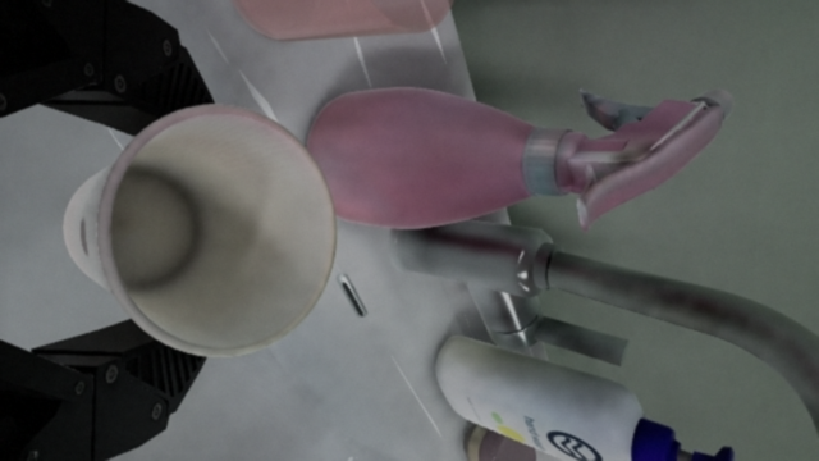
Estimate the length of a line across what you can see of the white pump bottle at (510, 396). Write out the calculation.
Real span ≈ 15.1 cm
Opposite edges: (436, 375), (633, 433)
Span in the image = √((633 − 436)² + (433 − 375)²) = 205 px
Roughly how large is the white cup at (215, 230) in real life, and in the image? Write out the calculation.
Real span ≈ 7.4 cm
Opposite edges: (128, 143), (303, 318)
Span in the image = √((303 − 128)² + (318 − 143)²) = 247 px
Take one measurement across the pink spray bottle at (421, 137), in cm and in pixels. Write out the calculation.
Real span ≈ 7.4 cm
Opposite edges: (421, 88), (421, 227)
Span in the image = 227 − 88 = 139 px
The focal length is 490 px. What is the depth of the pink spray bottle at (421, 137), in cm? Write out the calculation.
Depth = focal length × real span ÷ span in the image = 490 × 7.4 ÷ 139 = 26.1 cm
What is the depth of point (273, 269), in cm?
18.4
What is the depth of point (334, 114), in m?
0.274
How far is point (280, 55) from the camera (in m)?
0.270
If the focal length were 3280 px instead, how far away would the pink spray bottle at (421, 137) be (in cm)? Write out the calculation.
Depth = focal length × real span ÷ span in the image = 3280 × 7.4 ÷ 139 = 174.6 cm
